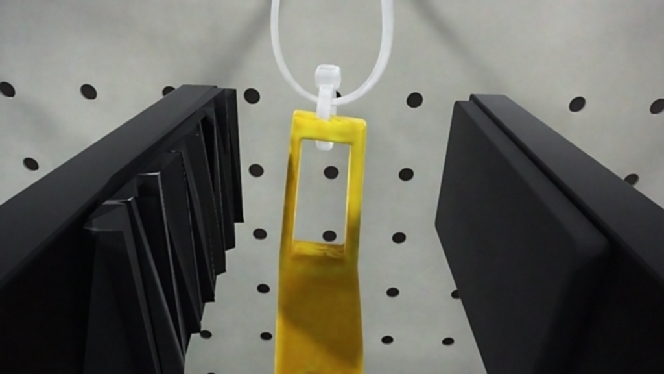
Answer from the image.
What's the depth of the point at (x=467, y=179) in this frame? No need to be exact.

7cm.

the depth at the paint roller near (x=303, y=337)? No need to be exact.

9cm.

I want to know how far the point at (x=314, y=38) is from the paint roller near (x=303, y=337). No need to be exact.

10cm.

